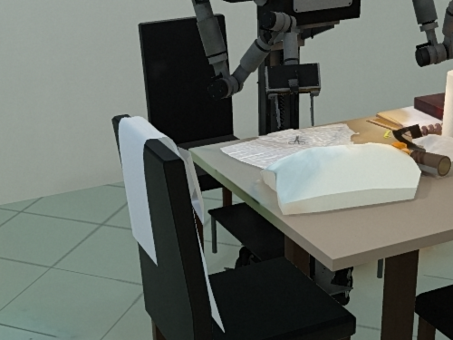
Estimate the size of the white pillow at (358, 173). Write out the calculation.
Physical size ~ 38.7 cm
Edges: (269, 186), (417, 165)
Size in the image = sqrt((417 - 269)**2 + (186 - 165)**2) = 149 px
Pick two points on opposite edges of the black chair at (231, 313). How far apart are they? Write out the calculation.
Physical size ~ 51.2 cm
Edges: (151, 323), (336, 300)
Size in the image = sqrt((336 - 151)**2 + (323 - 300)**2) = 186 px
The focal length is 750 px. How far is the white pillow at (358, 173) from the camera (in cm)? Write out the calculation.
Depth = focal length * physical size / size in the image = 750 * 38.7 / 149 = 194.8 cm
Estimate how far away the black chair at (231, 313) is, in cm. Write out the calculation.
Depth = focal length * physical size / size in the image = 750 * 51.2 / 186 = 206.5 cm
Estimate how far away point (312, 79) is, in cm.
223.2
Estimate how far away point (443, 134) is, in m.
2.222
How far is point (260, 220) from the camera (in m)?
2.867
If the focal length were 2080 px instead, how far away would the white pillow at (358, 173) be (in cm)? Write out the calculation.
Depth = focal length * physical size / size in the image = 2080 * 38.7 / 149 = 540.2 cm
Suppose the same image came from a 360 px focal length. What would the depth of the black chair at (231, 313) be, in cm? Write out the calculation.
Depth = focal length * physical size / size in the image = 360 * 51.2 / 186 = 99.1 cm
